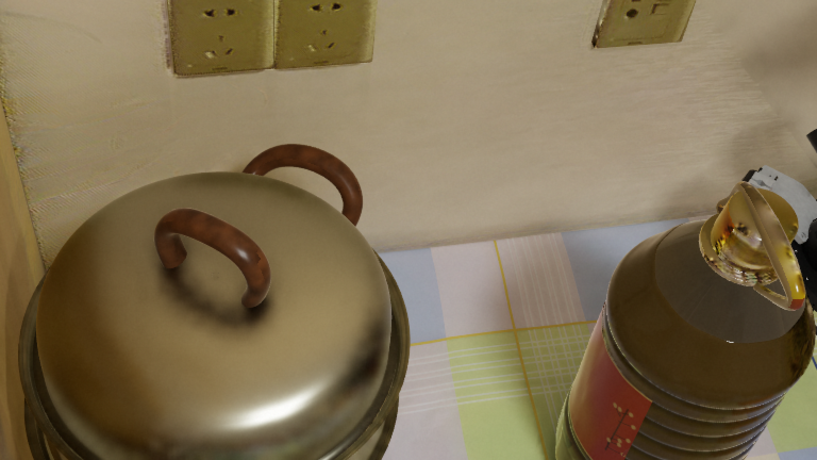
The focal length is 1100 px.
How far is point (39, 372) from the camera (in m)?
0.779
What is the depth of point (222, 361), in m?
0.718
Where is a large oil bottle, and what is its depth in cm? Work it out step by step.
Pixel: (684, 397)
Opposite edges: (604, 302), (801, 376)
Span in pixels = √((801 − 604)² + (376 − 302)²) = 210 px
Actual span ≈ 15.0 cm
Distance = focal length × actual span / span in pixels = 1100 × 15.0 / 210 = 78.6 cm
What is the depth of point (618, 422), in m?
0.867
